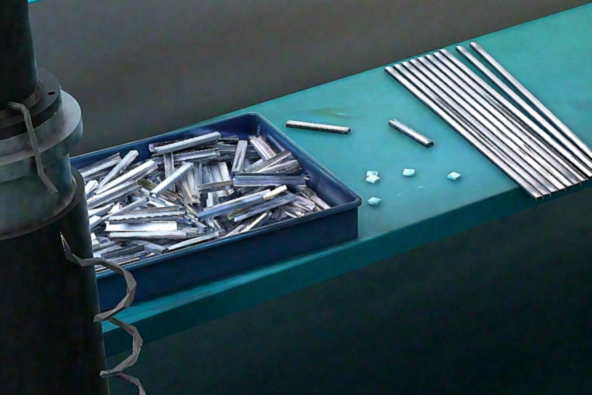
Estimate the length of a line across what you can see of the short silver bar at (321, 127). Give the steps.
Physical size ~ 7.8 cm
Opposite edges: (285, 123), (350, 131)
Size in the image = sqrt((350 - 285)**2 + (131 - 123)**2) = 65 px
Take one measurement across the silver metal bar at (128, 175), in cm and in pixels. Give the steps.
Physical size ~ 7.9 cm
Opposite edges: (94, 195), (154, 161)
Size in the image = sqrt((154 - 94)**2 + (195 - 161)**2) = 69 px
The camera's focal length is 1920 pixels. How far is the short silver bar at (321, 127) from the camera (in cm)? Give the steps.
Depth = focal length * physical size / size in the image = 1920 * 7.8 / 65 = 230.4 cm
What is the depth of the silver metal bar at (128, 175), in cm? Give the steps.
Depth = focal length * physical size / size in the image = 1920 * 7.9 / 69 = 219.8 cm
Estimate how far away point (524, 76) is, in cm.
236.6
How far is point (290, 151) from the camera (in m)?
2.14
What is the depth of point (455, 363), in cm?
311.5
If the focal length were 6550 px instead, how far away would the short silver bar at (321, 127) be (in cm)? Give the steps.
Depth = focal length * physical size / size in the image = 6550 * 7.8 / 65 = 786.0 cm
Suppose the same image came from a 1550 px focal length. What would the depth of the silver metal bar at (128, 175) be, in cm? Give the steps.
Depth = focal length * physical size / size in the image = 1550 * 7.9 / 69 = 177.5 cm
